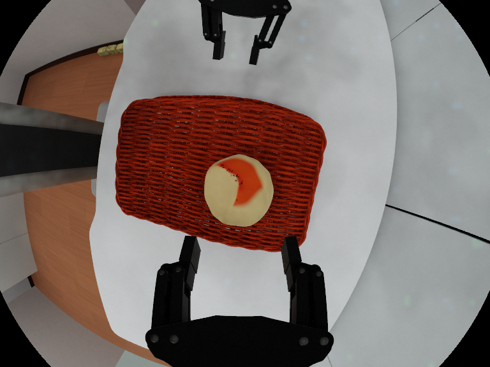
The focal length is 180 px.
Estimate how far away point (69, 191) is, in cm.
102.0
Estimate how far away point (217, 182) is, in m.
0.14
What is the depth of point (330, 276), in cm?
29.4
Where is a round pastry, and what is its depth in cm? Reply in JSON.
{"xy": [245, 181], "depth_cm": 12.9}
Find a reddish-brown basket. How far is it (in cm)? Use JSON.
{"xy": [128, 134], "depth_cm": 17.4}
